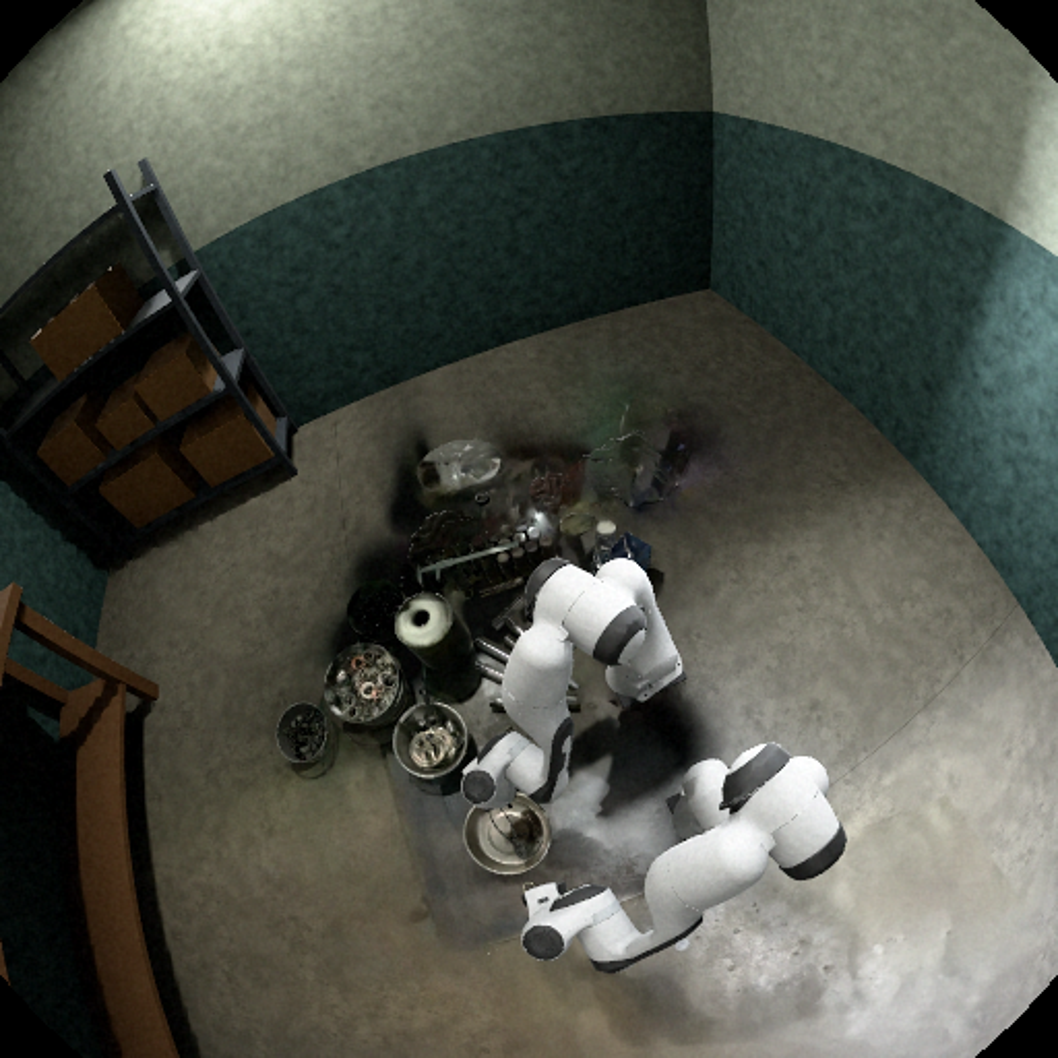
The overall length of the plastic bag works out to 0.34 metres.
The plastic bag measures 0.18 metres across.
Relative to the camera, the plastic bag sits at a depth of 1.79 metres.
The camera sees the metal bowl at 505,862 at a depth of 1.06 metres.
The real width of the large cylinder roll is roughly 0.16 metres.
